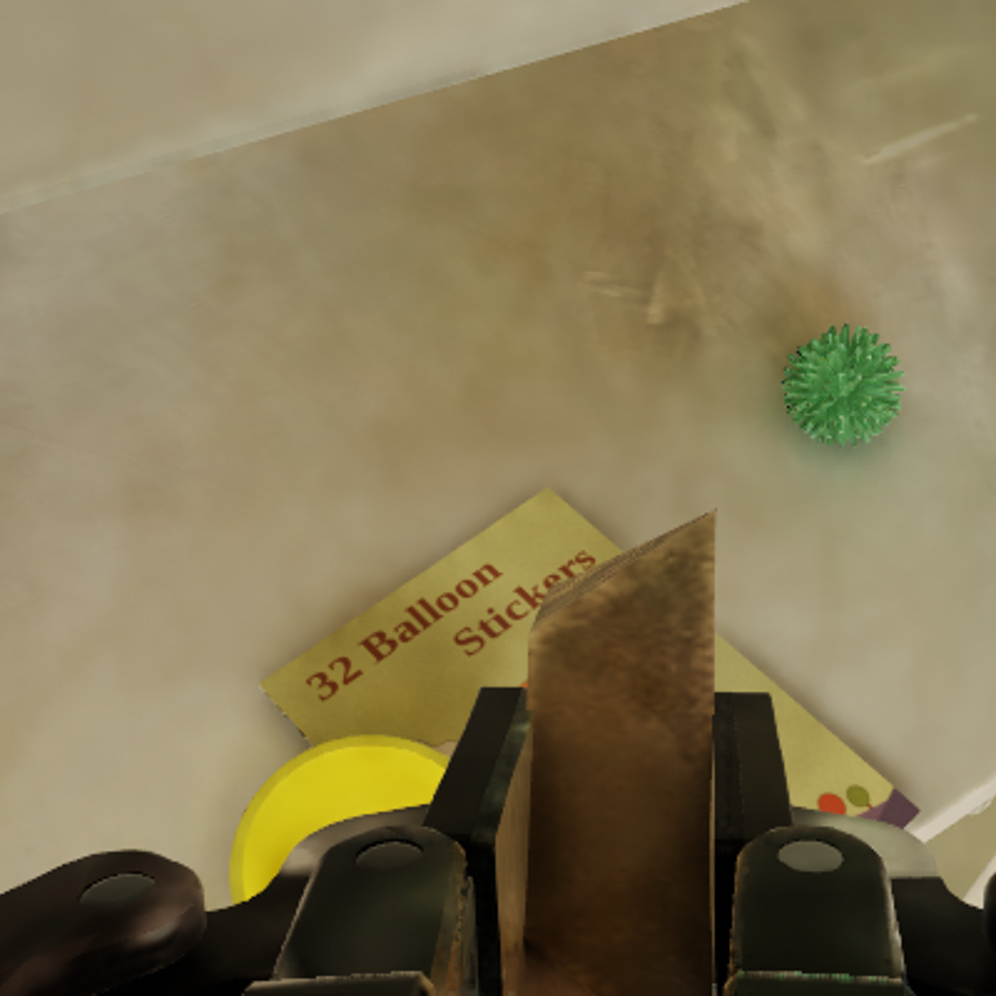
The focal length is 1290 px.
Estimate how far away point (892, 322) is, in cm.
45.6
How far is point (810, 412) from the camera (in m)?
0.400
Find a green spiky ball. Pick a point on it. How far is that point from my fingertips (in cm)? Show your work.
Where the fingertips would meet: at (625, 771), depth ≈ 14.8 cm
Green spiky ball: at (842, 377), depth ≈ 39.2 cm
Ahead = object depth − fingertip depth = 39.2 − 14.8 = 24.4 cm
Right of the fingertips ≈ 5.5 cm
Down from the fingertips ≈ -6.8 cm
Total distance = √(ahead² + right² + down²) = √(24.4² + 5.5² + (-6.8)²) = 25.9 cm
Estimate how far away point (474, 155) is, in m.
0.489
